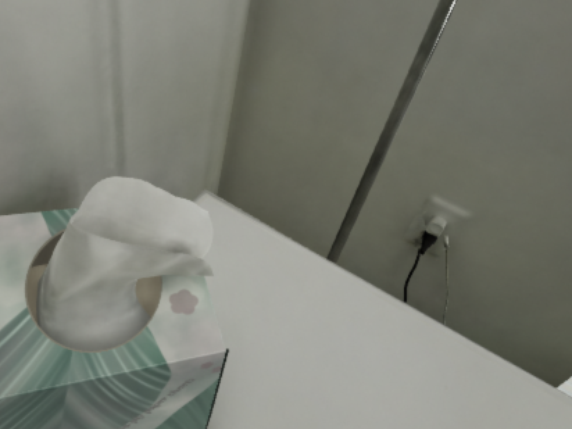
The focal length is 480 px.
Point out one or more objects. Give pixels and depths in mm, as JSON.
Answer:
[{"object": "tissue box", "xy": [161, 382], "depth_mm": 240}]

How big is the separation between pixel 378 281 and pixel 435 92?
16.62 inches

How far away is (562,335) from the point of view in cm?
87.6

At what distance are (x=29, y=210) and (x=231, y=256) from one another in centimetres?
29.1

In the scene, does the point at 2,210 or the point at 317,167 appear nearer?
the point at 2,210

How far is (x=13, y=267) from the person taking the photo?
239 mm

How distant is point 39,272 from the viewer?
0.898 ft

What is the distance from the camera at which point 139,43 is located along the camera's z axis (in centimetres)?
59.3

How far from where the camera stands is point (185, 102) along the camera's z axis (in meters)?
0.768

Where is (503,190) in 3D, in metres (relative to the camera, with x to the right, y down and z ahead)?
(0.333, -0.038, 0.778)

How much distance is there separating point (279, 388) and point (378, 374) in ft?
0.275

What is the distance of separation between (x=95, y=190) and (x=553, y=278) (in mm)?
809

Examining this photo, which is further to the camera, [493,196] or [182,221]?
[493,196]

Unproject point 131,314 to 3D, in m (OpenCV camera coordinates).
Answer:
(-0.085, 0.055, 0.258)

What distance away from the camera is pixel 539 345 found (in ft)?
2.988

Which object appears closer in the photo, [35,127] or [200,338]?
[200,338]

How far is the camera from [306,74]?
0.822 meters

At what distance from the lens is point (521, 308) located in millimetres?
885
